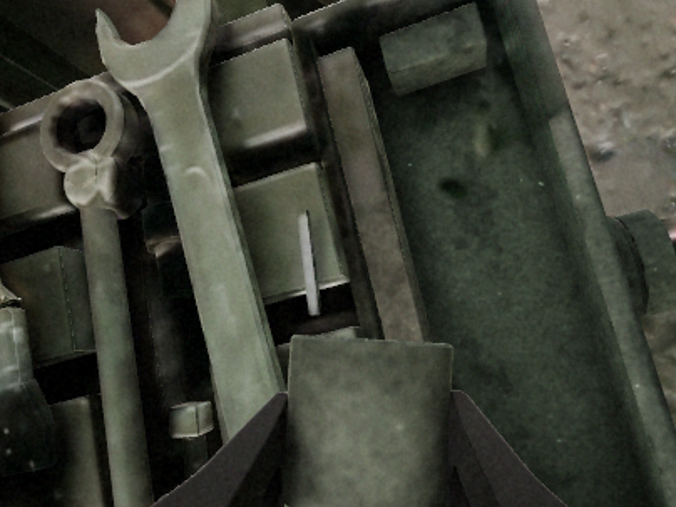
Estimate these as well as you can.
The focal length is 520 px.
What is the distance between the camera and the long ring spanner located at (104,183)? The depth is 20.9 cm.
i need the depth for the spot at pixel (181,7) 20.8 cm.
If I'm looking through this camera, how far away is the spot at pixel (121,193)? I'd estimate 21.4 cm.
distance from camera to the rectangular bar located at (404,315)? 18.8 cm or so.
Tell me how far into the scene the large wrench located at (216,241) sits, measured from the camera. Roughly 18.7 cm.
From this vantage point, how far off is the spot at pixel (424,303)? Maybe 21.8 cm.
Tell me the distance from the viewpoint to the spot at pixel (380,101). Around 23.9 cm.
